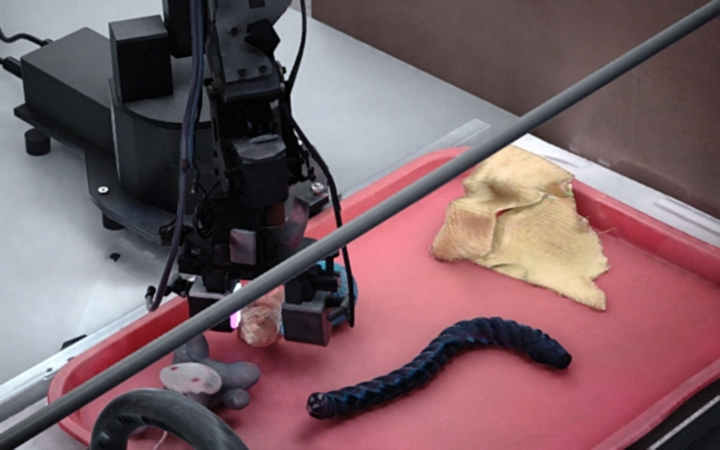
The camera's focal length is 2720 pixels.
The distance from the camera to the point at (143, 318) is 1.69 m.
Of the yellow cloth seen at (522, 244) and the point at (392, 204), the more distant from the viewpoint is the yellow cloth seen at (522, 244).
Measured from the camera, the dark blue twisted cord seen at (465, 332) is 1.67 m away.
